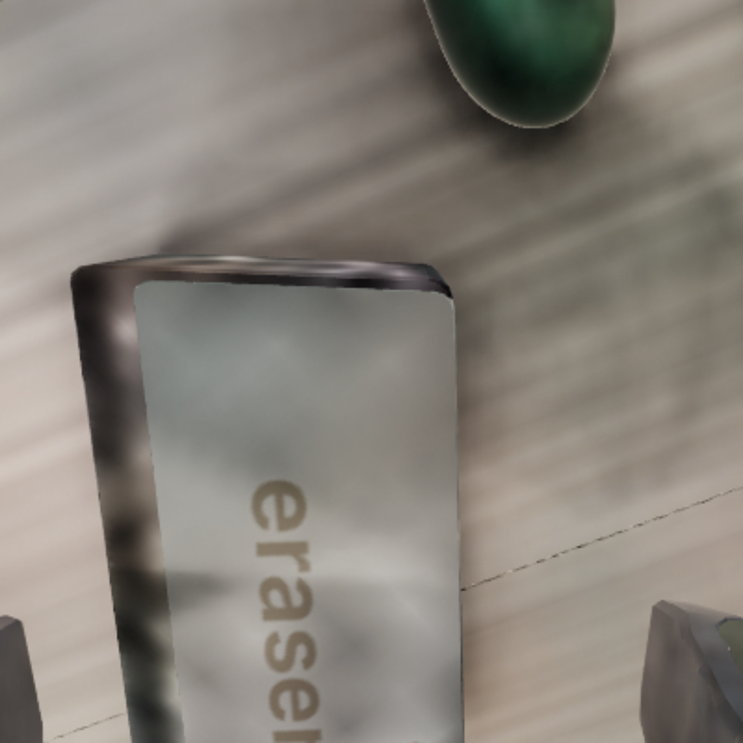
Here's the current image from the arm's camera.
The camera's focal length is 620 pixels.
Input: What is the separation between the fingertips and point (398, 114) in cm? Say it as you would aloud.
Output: Nine centimetres
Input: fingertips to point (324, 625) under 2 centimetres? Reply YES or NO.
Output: YES
